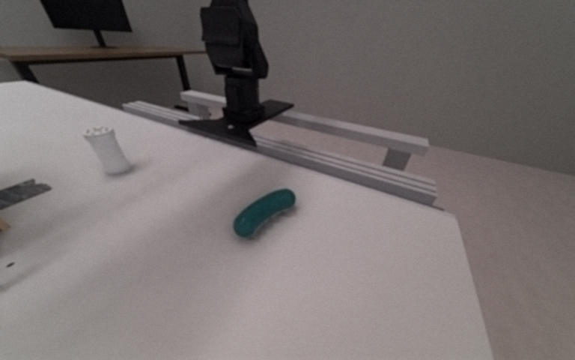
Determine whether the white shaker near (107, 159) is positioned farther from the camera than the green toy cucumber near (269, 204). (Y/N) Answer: Y.
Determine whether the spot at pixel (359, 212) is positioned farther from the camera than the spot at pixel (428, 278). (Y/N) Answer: Y.
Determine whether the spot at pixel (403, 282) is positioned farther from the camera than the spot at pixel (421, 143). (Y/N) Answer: N.
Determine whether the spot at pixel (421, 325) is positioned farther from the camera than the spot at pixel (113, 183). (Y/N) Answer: N.
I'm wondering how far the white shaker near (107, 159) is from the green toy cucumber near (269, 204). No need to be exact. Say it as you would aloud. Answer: Twenty-two centimetres.
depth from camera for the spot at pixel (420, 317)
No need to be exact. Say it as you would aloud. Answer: Fourteen centimetres.
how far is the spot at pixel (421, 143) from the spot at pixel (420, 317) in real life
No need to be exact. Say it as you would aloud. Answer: Thirty-one centimetres.
